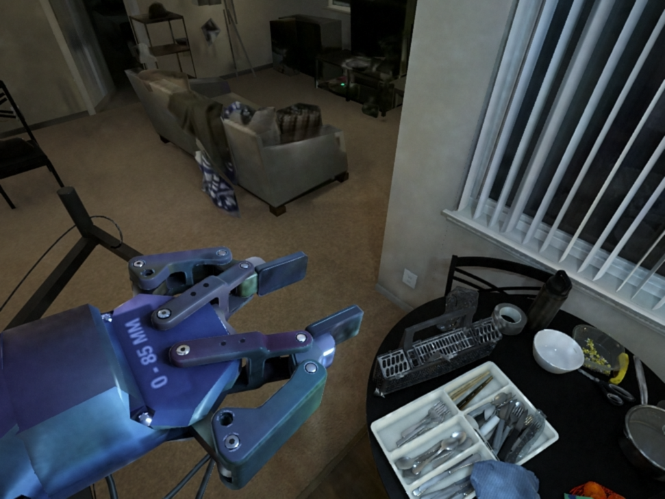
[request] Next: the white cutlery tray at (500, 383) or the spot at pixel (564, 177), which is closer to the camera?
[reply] white cutlery tray at (500, 383)
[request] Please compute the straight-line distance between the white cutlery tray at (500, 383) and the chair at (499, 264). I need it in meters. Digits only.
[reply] 0.52
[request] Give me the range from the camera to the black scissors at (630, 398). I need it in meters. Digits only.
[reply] 1.24
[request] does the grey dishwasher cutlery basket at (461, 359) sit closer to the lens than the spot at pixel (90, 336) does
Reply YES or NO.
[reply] NO
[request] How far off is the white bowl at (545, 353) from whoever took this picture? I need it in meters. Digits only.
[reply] 1.37
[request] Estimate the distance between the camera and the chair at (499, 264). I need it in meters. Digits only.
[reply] 1.59
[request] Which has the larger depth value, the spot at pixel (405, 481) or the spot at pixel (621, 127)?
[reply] spot at pixel (621, 127)
